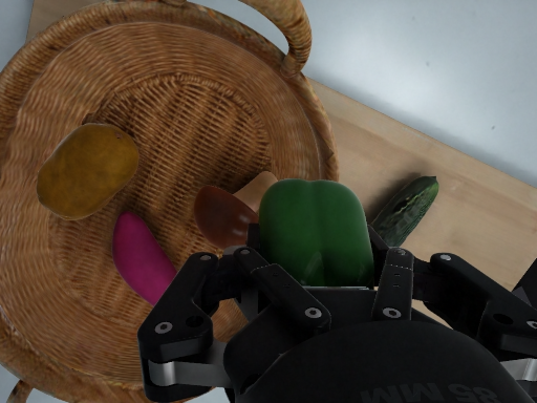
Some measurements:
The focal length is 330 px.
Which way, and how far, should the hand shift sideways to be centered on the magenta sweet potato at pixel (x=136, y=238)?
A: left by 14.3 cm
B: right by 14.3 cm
A
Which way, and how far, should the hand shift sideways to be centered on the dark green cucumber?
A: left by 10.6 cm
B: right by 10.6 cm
B
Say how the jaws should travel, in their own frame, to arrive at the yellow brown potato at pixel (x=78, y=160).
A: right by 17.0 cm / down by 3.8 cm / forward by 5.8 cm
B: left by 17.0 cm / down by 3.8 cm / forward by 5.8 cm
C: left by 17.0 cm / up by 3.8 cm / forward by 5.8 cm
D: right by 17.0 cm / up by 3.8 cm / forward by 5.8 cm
C
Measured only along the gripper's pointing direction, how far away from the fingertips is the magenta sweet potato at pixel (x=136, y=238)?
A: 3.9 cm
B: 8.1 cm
B
